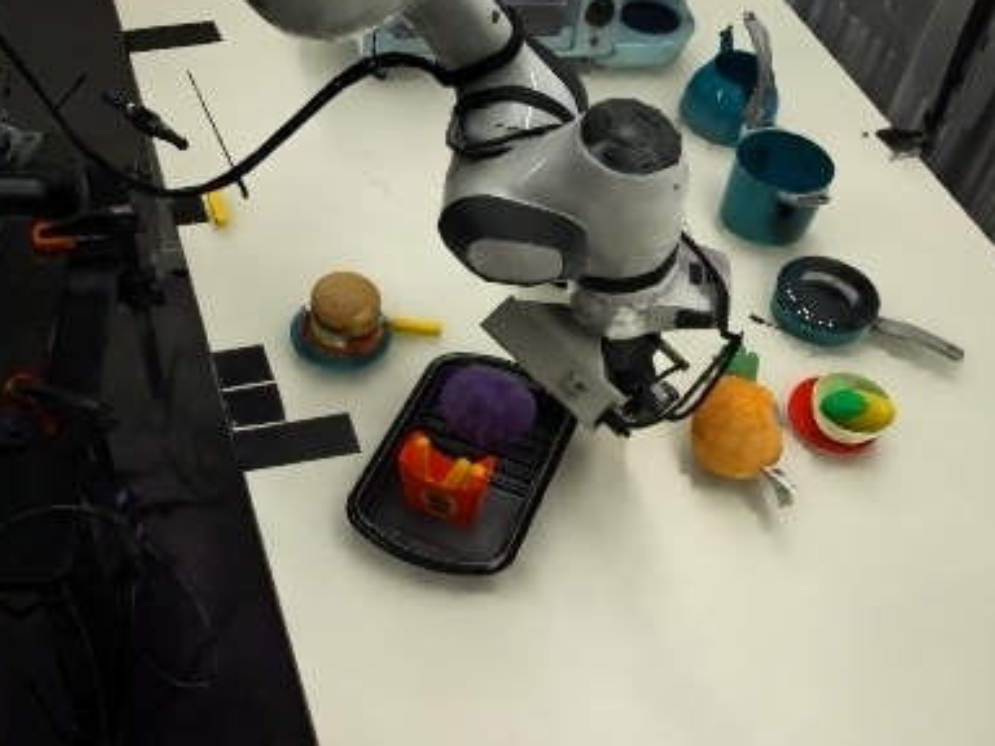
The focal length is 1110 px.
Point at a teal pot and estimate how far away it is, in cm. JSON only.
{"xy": [778, 185], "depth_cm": 131.5}
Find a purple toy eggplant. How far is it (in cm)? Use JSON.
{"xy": [478, 415], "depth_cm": 99.8}
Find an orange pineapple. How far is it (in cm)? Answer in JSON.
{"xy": [750, 413], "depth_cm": 99.8}
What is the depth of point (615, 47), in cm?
140.5
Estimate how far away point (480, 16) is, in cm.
76.2
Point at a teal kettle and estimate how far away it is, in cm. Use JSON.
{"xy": [737, 73], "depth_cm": 141.0}
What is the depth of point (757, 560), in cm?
100.7
